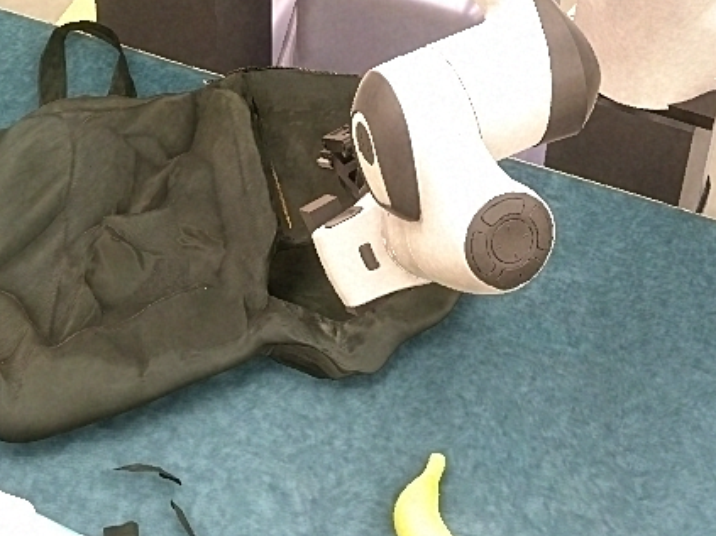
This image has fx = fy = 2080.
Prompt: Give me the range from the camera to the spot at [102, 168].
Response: Approx. 1.82 metres.

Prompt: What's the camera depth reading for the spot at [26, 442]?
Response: Approx. 1.69 metres.

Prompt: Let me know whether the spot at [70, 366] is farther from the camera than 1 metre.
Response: Yes.

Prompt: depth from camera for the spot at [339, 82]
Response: Approx. 1.83 metres.

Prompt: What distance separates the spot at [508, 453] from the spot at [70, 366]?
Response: Approx. 0.36 metres.

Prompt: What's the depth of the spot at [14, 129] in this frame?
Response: Approx. 1.86 metres.

